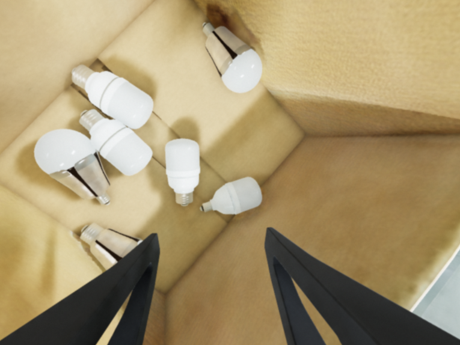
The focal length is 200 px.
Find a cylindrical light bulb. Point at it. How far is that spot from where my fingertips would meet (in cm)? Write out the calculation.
Where the fingertips would meet: at (212, 240), depth ≈ 11.0 cm
Cylindrical light bulb: at (129, 100), depth ≈ 23.6 cm
Ahead = object depth - fingertip depth = 23.6 - 11.0 = 12.6 cm
Right of the fingertips ≈ -10.0 cm
Down from the fingertips ≈ -12.2 cm
Distance = sqrt(ahead^2 + right^2 + down^2) = sqrt(12.6^2 + (-10.0)^2 + (-12.2)^2) = 20.2 cm
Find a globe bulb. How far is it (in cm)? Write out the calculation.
Location: (230, 60)
Edge pixels: (219, 26), (250, 89)
Size in the image = sqrt((250 - 219)^2 + (89 - 26)^2) = 70 px
True size ≈ 9.0 cm
Depth = focal length * true size / size in the image = 200 * 9.0 / 70 = 25.7 cm
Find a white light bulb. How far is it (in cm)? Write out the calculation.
Location: (178, 158)
Edge pixels: (181, 138), (184, 206)
Size in the image = sqrt((184 - 181)^2 + (206 - 138)^2) = 68 px
True size ≈ 9.6 cm
Depth = focal length * true size / size in the image = 200 * 9.6 / 68 = 28.2 cm
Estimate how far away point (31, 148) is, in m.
0.259
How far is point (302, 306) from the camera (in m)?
0.085
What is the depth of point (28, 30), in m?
0.153
